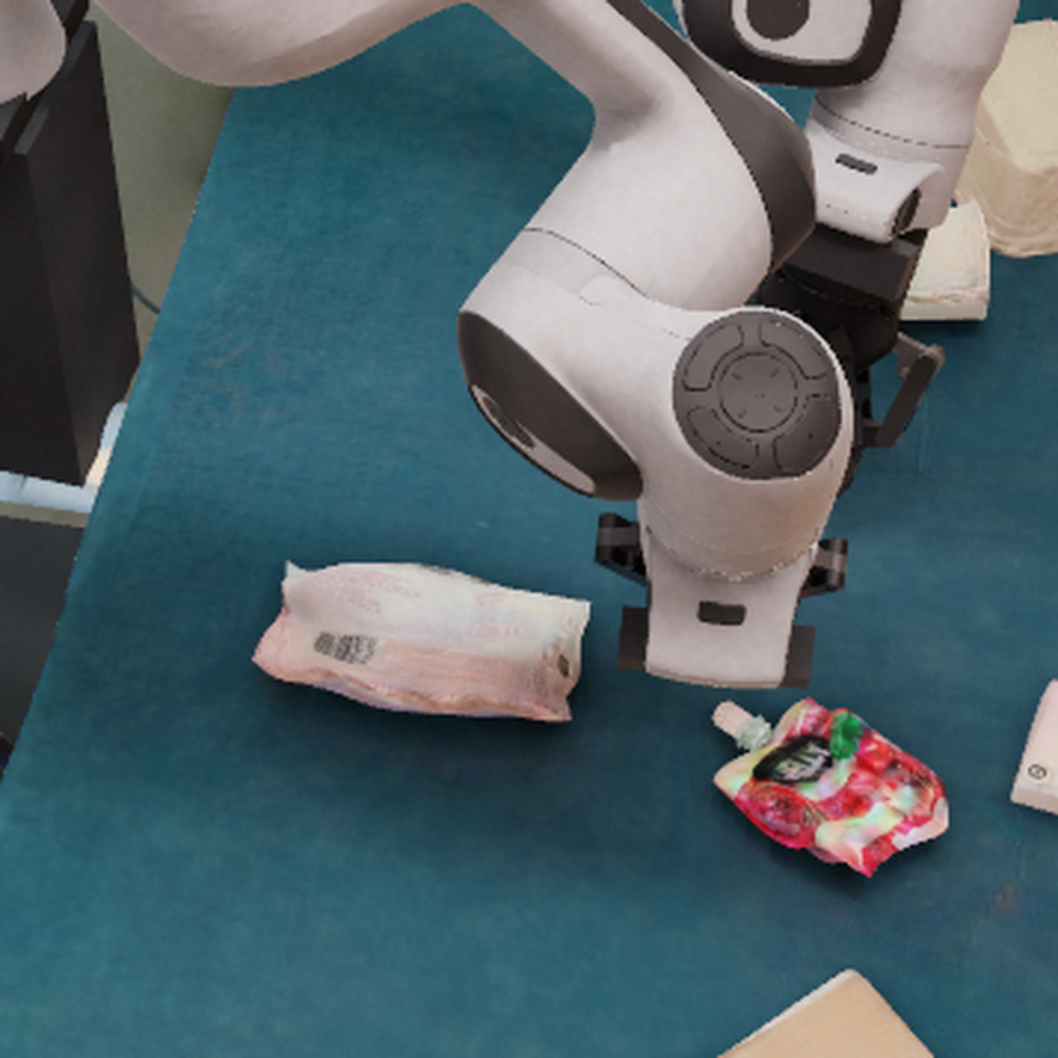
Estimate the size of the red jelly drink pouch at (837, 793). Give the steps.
Actual size ~ 11.6 cm
Edge pixels: (741, 723), (909, 846)
Apparent size = sqrt((909 - 741)**2 + (846 - 723)**2) = 208 px
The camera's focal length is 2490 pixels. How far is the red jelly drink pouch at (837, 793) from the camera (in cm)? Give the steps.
Depth = focal length * actual size / apparent size = 2490 * 11.6 / 208 = 138.9 cm
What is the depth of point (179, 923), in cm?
130.9
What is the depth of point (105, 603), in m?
1.432
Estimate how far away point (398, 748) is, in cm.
137.5
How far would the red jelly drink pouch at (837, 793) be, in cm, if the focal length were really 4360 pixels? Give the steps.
Depth = focal length * actual size / apparent size = 4360 * 11.6 / 208 = 243.2 cm
